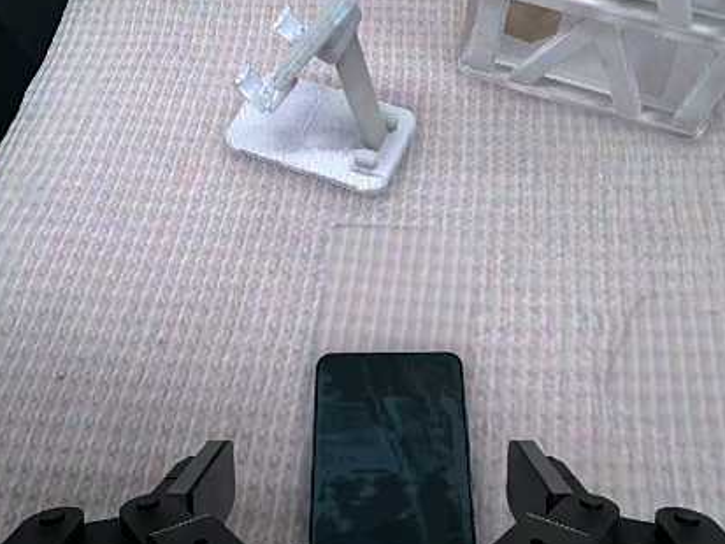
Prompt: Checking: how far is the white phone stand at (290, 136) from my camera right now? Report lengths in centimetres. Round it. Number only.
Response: 34

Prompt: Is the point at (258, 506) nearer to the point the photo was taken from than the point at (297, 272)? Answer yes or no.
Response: yes

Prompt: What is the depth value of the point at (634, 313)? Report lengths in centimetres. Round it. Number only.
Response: 28

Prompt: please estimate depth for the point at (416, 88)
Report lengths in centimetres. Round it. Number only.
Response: 36

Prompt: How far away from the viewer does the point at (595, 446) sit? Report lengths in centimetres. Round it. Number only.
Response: 25

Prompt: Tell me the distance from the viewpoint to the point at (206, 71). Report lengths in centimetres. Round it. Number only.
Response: 38

